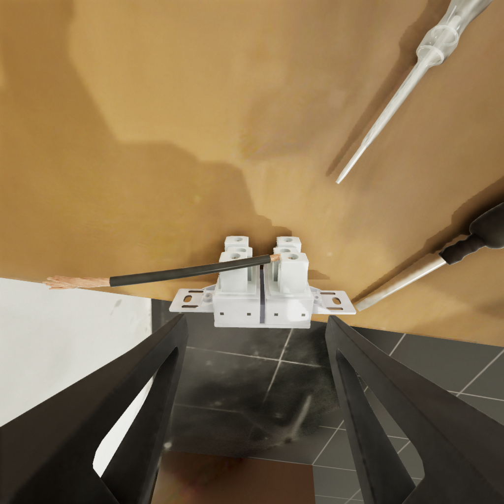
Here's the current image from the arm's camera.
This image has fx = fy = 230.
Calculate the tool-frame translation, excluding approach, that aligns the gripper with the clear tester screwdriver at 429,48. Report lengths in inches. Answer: right 2.4 inches / up 4.3 inches
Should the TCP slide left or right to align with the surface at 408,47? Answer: right
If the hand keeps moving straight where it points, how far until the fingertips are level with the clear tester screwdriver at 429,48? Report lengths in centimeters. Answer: 2.8 centimeters
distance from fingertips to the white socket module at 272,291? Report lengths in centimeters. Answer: 1.8 centimeters
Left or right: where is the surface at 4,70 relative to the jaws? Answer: left
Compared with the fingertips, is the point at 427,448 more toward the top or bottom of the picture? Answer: bottom
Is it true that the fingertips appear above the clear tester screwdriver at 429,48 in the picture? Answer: no
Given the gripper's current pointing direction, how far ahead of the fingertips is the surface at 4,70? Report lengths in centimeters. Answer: 3.7 centimeters
